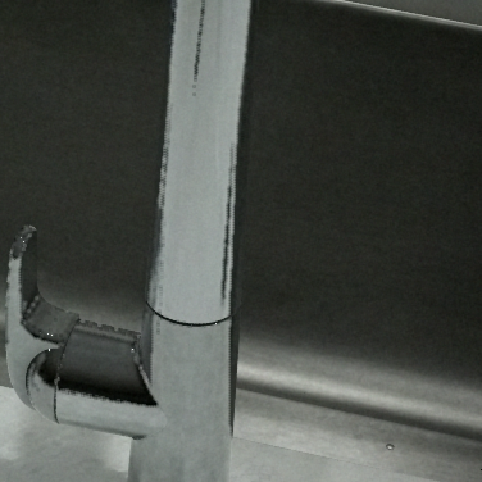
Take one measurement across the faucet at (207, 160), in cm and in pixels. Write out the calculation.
Real size ≈ 3.5 cm
Opposite edges: (156, 157), (249, 163)
Apparent size = sqrt((249 - 156)^2 + (163 - 157)^2) = 93 px
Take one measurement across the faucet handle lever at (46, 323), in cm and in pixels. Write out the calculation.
Real size ≈ 2.8 cm
Opposite edges: (5, 322), (74, 325)
Apparent size = sqrt((74 - 5)^2 + (325 - 322)^2) = 69 px
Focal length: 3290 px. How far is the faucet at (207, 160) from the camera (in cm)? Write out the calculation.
Distance from the camera = focal length * real size / apparent size = 3290 * 3.5 / 93 = 123.8 cm
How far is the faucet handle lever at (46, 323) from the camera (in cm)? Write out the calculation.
Distance from the camera = focal length * real size / apparent size = 3290 * 2.8 / 69 = 133.5 cm
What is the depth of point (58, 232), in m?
1.874
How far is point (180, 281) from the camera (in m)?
1.273
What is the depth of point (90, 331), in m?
1.327
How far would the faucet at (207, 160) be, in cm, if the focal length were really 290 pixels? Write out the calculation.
Distance from the camera = focal length * real size / apparent size = 290 * 3.5 / 93 = 10.9 cm
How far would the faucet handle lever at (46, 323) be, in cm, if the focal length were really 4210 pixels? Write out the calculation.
Distance from the camera = focal length * real size / apparent size = 4210 * 2.8 / 69 = 170.8 cm
